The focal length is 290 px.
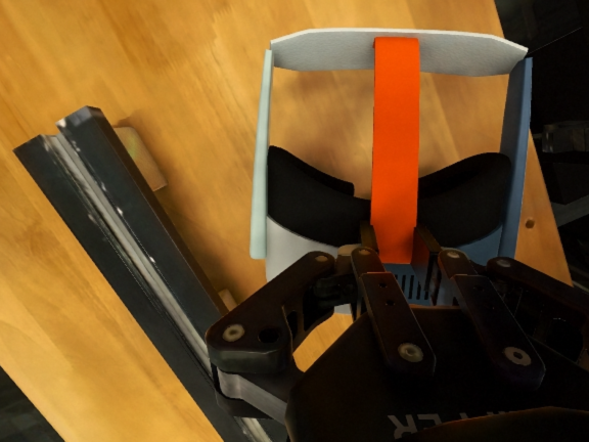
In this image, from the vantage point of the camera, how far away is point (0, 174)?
1.018ft

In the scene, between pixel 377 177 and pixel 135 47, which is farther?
pixel 135 47

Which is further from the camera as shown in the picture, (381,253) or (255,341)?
(381,253)

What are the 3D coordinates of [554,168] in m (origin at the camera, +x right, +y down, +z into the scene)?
(0.744, -0.151, 0.734)

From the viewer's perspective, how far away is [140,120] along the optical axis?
0.280m

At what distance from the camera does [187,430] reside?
1.188 feet

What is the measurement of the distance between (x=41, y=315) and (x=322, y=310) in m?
0.358

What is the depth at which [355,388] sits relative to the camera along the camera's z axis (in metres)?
0.066

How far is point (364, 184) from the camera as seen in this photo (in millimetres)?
267

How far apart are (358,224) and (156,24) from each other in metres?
0.242

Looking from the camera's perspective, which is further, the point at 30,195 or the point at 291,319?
the point at 30,195

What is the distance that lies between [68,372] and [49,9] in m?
0.358

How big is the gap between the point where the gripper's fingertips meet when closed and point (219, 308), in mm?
160

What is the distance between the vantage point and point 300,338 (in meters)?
0.109

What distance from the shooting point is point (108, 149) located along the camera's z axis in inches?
8.99

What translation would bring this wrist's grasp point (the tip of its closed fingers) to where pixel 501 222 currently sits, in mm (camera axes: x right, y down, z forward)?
(77, -9, 6)

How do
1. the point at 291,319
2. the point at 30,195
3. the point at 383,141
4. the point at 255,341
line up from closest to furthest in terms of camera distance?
the point at 255,341
the point at 291,319
the point at 383,141
the point at 30,195

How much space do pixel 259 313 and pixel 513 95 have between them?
0.186 m

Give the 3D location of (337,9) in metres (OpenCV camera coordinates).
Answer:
(0.037, -0.174, 0.236)

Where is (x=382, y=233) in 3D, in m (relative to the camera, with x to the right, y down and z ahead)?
(0.049, 0.007, 0.153)

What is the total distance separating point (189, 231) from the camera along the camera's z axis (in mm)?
301

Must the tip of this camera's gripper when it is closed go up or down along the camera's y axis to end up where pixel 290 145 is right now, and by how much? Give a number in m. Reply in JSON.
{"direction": "up", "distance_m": 0.078}

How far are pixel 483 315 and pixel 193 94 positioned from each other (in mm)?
275

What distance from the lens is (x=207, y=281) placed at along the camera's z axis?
255 millimetres

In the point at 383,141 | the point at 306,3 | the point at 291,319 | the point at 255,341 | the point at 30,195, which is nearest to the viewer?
the point at 255,341

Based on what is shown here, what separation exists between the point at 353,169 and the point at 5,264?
0.361m

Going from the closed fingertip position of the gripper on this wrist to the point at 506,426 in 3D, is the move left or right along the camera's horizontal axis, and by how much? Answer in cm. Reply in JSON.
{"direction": "left", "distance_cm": 3.0}
